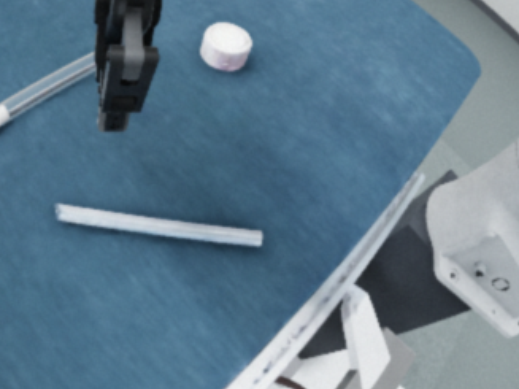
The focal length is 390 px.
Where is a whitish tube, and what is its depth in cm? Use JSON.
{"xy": [184, 231], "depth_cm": 33.5}
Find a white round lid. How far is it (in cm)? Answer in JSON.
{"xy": [219, 48], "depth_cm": 44.2}
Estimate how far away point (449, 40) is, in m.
0.716
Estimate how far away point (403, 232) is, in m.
0.442
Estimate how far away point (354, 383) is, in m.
0.356
